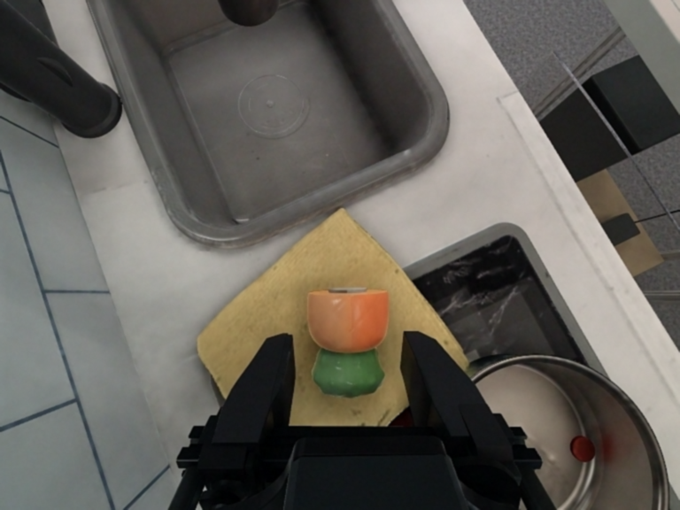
Seen from the camera, which is farther off, the point at (455, 100) or the point at (602, 101)?
Answer: point at (602, 101)
Distance to the point at (601, 11) exceeds distance to the point at (490, 241) by how much? (Unit: millimetres) Digits only.
Answer: 761
What depth would a depth sensor at the camera report for the point at (307, 11)? (Unit: millimetres) Digits only.
Answer: 261
what's the real distance the point at (490, 241) to the point at (94, 323)
(Unit: millimetres) Digits only.
Answer: 217
